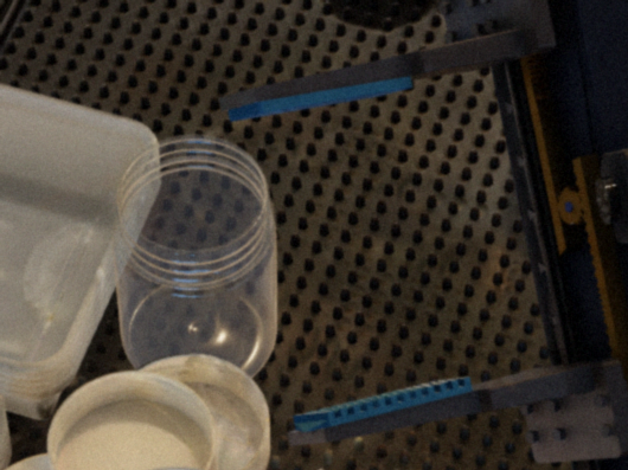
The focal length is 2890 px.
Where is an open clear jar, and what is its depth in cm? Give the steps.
Position in the image: (226, 271)
Edges: (113, 256), (276, 256)
Apparent size = 276 - 113 = 163 px
Actual size ≈ 6.1 cm
Distance = focal length · actual size / apparent size = 2890 · 6.1 / 163 = 108.2 cm
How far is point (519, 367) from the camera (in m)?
1.144
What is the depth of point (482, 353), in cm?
114.8
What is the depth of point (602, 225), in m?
0.773
